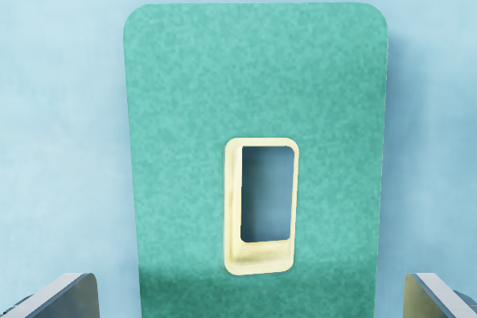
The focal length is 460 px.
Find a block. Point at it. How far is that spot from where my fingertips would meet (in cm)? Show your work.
Where the fingertips would meet: pixel (252, 298), depth ≈ 13.3 cm
Block: pixel (329, 69), depth ≈ 12.3 cm
Ahead = object depth - fingertip depth = 12.3 - 13.3 = -1.0 cm
Right of the fingertips ≈ 2.2 cm
Down from the fingertips ≈ -6.4 cm
Straight-line distance = √(ahead² + right² + down²) = √((-1.0)² + 2.2² + (-6.4)²) = 6.8 cm
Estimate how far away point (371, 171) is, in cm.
12.9
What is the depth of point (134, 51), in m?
0.122
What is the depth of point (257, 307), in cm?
13.7
